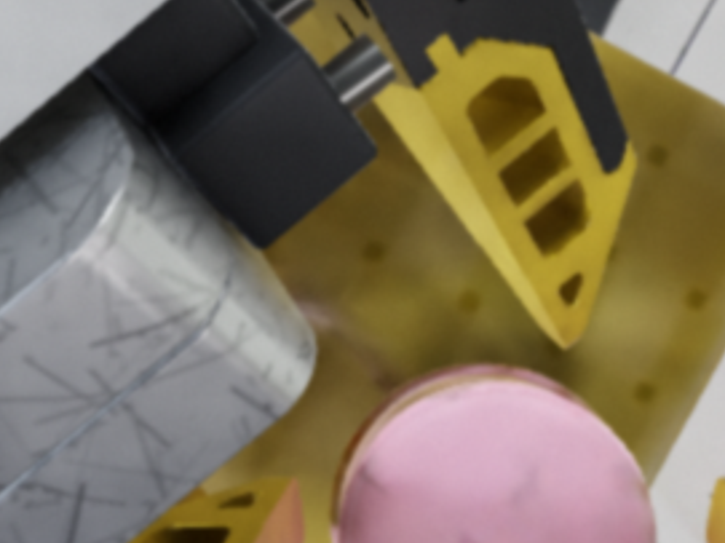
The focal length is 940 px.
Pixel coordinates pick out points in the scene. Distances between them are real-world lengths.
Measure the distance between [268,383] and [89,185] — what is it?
0.063 feet

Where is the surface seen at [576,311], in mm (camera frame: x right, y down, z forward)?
(38, 7, 162)

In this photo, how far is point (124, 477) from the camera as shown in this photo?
71 millimetres

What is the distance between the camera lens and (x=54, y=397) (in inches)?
2.53

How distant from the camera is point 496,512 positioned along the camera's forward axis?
0.490 ft

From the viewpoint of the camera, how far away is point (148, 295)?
0.208 feet

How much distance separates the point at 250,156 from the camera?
0.239ft

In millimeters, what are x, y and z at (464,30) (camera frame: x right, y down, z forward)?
(14, -31, 129)

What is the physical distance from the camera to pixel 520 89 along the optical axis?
0.145m

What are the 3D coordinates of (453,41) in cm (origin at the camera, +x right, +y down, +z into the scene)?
(1.3, -3.0, 12.9)

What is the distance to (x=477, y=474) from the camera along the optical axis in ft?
0.493

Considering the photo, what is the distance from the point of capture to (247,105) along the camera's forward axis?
7.1 centimetres

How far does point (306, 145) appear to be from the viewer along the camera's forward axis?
2.92 inches
